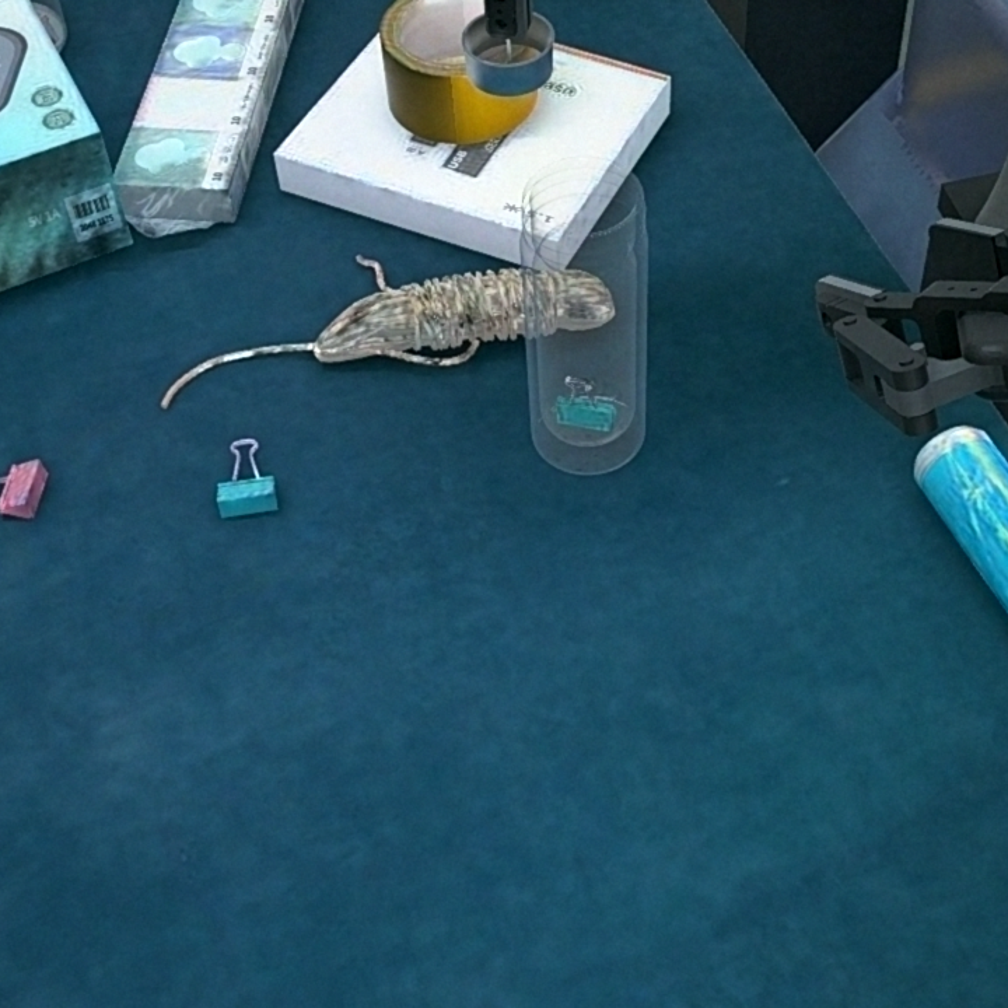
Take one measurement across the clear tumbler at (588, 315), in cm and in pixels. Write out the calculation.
True size ≈ 6.5 cm
Edge pixels: (523, 315), (646, 315)
Apparent size = 646 - 523 = 123 px
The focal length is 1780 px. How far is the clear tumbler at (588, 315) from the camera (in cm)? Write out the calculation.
Depth = focal length * true size / apparent size = 1780 * 6.5 / 123 = 94.1 cm
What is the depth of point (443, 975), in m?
0.838
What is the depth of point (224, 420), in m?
1.059
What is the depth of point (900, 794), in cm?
88.8
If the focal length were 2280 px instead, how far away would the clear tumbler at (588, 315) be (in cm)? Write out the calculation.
Depth = focal length * true size / apparent size = 2280 * 6.5 / 123 = 120.5 cm
